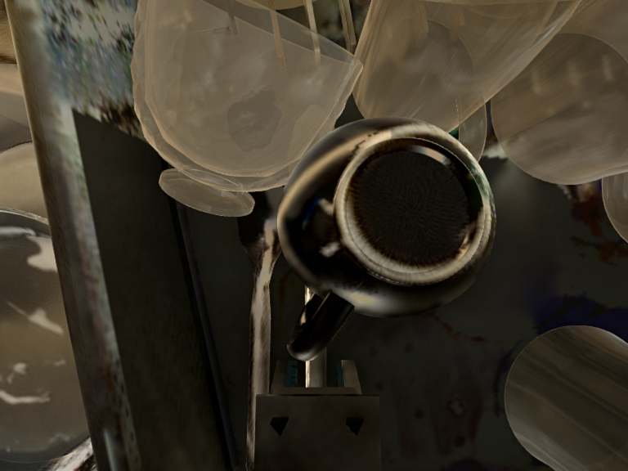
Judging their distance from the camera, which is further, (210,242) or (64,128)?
(210,242)

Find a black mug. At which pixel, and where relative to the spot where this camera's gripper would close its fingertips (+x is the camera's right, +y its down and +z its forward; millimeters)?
(413, 225), offset (31, -72, -56)

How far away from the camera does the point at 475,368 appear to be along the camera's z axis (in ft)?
0.617

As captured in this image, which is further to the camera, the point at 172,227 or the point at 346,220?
the point at 172,227

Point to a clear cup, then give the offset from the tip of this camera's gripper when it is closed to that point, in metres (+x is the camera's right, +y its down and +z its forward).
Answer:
[237,82], offset (-0.023, -0.114, -0.065)

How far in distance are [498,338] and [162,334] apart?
15.4 cm

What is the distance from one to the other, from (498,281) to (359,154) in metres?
0.112

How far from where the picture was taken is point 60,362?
0.282 meters

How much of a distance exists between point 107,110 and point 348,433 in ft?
0.441

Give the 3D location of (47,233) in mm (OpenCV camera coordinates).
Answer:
(-191, -1, 275)

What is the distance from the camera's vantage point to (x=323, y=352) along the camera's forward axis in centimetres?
18.4

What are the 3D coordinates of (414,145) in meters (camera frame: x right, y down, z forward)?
(0.031, -0.028, 0.121)

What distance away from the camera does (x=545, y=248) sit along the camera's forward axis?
0.187m

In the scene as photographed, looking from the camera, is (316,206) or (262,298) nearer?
(316,206)

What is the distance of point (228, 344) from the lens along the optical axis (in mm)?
188

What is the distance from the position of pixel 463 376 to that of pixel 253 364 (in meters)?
0.102

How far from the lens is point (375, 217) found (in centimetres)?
12.2

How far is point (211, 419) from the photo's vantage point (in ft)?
0.582

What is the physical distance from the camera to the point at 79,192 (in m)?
0.116
